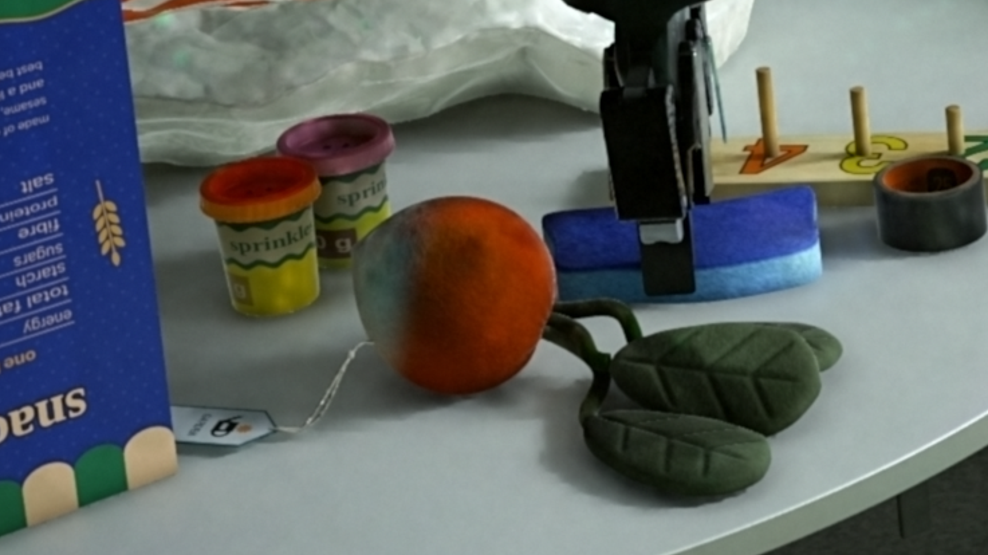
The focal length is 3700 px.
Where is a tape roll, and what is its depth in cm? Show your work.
Location: (956, 219)
Opposite edges: (875, 208), (985, 199)
Size in the image = √((985 - 875)² + (208 - 199)²) = 110 px
Actual size ≈ 4.6 cm
Depth = focal length · actual size / size in the image = 3700 · 4.6 / 110 = 154.7 cm
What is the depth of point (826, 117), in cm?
169.0
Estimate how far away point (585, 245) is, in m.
1.540
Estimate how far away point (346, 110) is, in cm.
169.6
